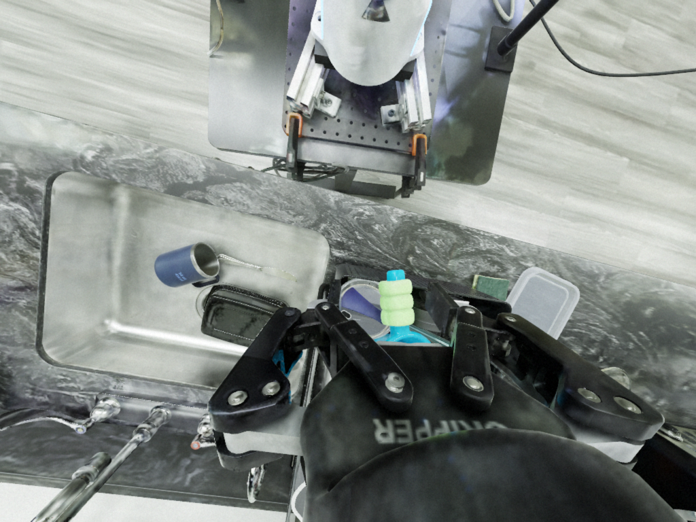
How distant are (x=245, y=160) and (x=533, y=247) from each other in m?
1.334

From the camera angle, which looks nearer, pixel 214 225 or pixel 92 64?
pixel 214 225

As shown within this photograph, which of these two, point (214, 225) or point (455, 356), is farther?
point (214, 225)

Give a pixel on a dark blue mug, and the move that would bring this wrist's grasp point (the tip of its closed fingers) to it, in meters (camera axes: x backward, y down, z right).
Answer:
(185, 268), offset (-0.315, -0.005, -0.392)

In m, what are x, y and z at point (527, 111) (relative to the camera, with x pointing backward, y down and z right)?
(-1.275, -0.881, 1.061)

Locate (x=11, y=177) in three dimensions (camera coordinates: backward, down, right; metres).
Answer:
(-0.386, -0.149, -0.602)

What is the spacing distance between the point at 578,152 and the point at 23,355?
242.0cm

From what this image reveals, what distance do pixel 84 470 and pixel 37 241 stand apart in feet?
1.394

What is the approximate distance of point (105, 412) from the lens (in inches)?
16.86

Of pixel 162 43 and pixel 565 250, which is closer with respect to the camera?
pixel 162 43

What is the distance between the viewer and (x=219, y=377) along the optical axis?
51.8 cm

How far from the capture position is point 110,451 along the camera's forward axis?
42.2 cm

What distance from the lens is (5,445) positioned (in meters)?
0.394

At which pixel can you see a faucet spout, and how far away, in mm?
(100, 468), 255 mm

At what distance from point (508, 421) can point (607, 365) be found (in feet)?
2.596

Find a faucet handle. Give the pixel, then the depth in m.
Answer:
(9, 418), 0.361 m

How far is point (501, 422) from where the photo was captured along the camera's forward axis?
0.065 metres

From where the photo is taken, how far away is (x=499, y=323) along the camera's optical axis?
11.4 cm

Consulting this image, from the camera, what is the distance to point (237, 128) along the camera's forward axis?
434 mm

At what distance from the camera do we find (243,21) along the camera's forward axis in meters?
0.408
